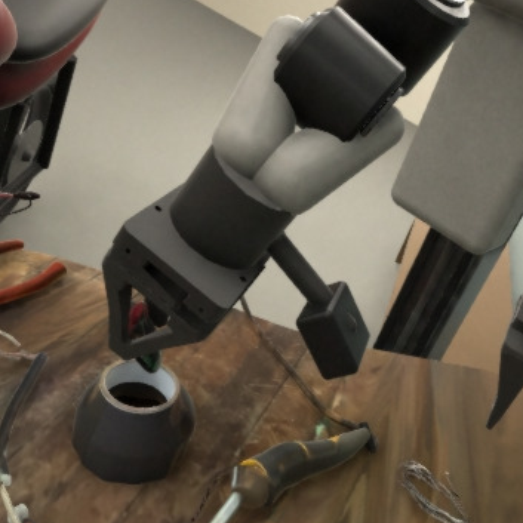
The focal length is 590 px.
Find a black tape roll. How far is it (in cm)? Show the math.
Pixel: (150, 431)
Opposite edges: (75, 411), (192, 434)
Apparent size = sqrt((192 - 75)^2 + (434 - 411)^2) = 119 px
Actual size ≈ 7.8 cm
Depth = focal length * actual size / apparent size = 590 * 7.8 / 119 = 38.7 cm
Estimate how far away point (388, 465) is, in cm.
48.0
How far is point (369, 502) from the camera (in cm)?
44.3
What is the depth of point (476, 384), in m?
0.616
